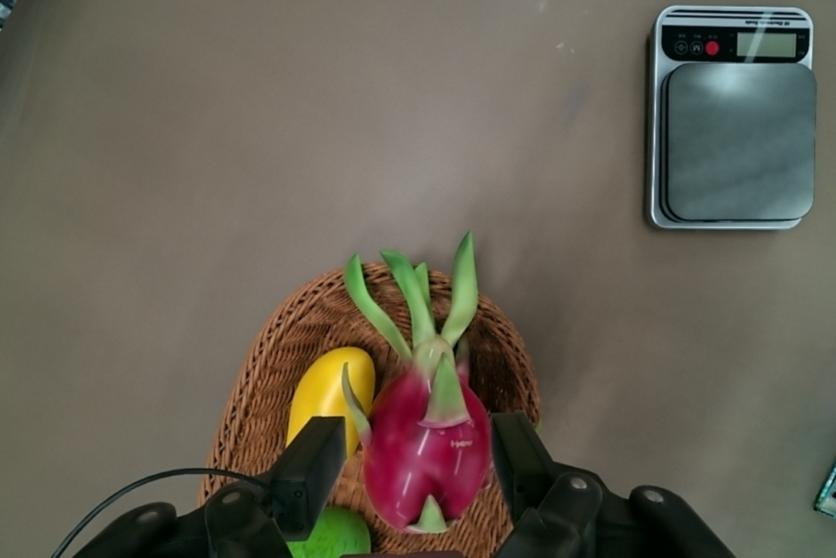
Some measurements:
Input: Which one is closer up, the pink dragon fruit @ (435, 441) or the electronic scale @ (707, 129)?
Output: the pink dragon fruit
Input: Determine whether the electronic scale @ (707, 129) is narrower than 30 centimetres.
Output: yes
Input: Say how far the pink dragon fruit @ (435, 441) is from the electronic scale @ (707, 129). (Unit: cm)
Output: 34.9 centimetres
